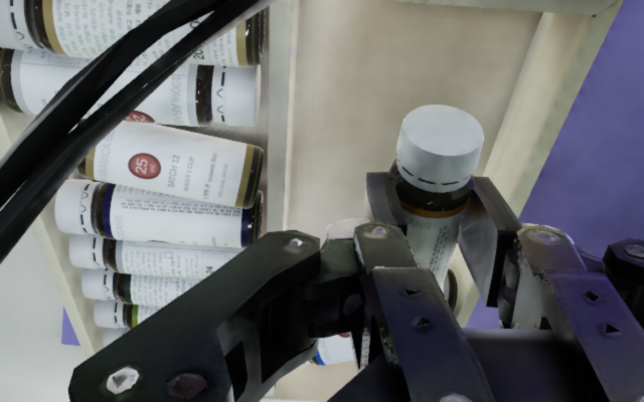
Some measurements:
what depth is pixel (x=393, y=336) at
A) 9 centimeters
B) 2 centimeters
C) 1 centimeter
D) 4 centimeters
A) 9 centimeters
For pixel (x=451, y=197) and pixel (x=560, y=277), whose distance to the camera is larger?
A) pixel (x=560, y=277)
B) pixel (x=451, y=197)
B) pixel (x=451, y=197)
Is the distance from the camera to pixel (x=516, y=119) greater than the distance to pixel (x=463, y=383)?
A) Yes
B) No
A) Yes
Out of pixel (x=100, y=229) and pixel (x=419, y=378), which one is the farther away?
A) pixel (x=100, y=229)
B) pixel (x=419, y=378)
A) pixel (x=100, y=229)
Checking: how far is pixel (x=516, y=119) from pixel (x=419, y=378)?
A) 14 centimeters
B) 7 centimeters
A) 14 centimeters
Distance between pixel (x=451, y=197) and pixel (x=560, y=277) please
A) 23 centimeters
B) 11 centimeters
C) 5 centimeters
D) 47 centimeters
C) 5 centimeters
